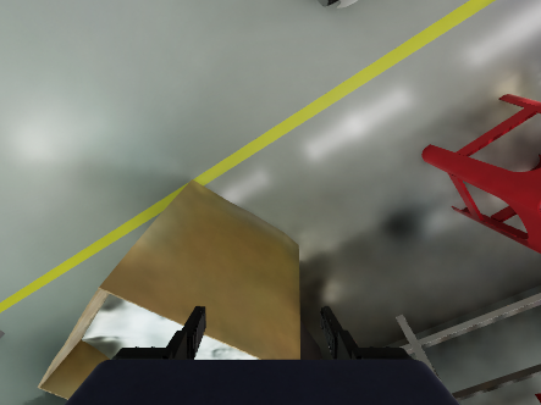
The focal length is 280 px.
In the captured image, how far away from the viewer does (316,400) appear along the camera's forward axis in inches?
4.05

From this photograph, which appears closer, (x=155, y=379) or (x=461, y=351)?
(x=155, y=379)

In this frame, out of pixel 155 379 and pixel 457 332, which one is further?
pixel 457 332

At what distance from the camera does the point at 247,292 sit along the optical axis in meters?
0.804

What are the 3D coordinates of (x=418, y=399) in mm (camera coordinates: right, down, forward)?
(53, 71, 105)

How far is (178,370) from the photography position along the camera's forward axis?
0.116 metres

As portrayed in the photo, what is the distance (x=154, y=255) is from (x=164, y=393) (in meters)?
0.618

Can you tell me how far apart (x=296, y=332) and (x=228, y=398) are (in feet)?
2.555

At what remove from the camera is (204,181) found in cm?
109.8

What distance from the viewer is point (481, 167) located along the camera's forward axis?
0.837 m

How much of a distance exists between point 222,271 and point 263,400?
72.0 cm

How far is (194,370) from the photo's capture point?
0.382ft

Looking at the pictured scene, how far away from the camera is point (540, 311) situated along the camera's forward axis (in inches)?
55.97

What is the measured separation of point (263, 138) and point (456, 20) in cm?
71.0

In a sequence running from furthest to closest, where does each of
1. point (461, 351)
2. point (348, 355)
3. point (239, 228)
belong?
point (461, 351) > point (239, 228) > point (348, 355)

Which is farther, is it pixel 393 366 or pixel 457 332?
pixel 457 332

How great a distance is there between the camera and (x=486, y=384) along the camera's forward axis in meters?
1.400

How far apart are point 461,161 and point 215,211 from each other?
823mm

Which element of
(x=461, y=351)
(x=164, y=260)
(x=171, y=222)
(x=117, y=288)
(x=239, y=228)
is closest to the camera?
(x=117, y=288)

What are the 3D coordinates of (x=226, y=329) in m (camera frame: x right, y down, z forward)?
(-0.106, 0.297, 0.655)

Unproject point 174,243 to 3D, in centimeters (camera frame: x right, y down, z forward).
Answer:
(-26.3, 10.9, 74.7)

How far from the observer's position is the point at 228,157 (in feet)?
3.480

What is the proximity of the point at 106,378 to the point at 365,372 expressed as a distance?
0.104 meters
